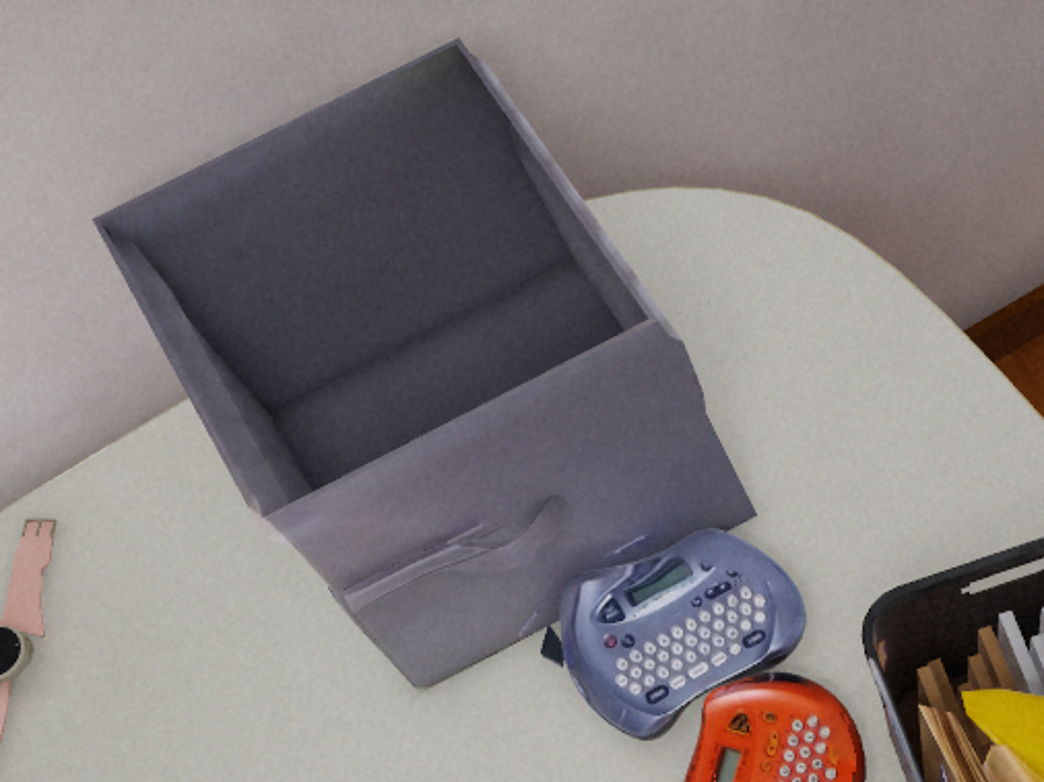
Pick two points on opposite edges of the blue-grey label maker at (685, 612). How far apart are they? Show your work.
True size ≈ 15.9 cm
Edge pixels: (573, 682), (773, 559)
Size in pixels = √((773 − 573)² + (682 − 559)²) = 235 px
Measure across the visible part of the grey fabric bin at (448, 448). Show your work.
True size ≈ 27.7 cm
Edge pixels: (229, 473), (625, 258)
Size in pixels = √((625 − 229)² + (473 − 258)²) = 451 px
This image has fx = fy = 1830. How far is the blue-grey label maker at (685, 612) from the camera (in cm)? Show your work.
Depth = focal length × true size ÷ size in pixels = 1830 × 15.9 ÷ 235 = 123.8 cm
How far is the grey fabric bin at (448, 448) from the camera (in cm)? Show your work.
Depth = focal length × true size ÷ size in pixels = 1830 × 27.7 ÷ 451 = 112.4 cm
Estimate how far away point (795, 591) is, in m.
1.237
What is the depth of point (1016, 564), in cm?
111.4
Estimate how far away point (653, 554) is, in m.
1.287
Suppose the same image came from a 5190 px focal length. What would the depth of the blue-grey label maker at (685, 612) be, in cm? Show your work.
Depth = focal length × true size ÷ size in pixels = 5190 × 15.9 ÷ 235 = 351.2 cm
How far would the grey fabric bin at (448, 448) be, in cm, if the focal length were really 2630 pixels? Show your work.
Depth = focal length × true size ÷ size in pixels = 2630 × 27.7 ÷ 451 = 161.5 cm
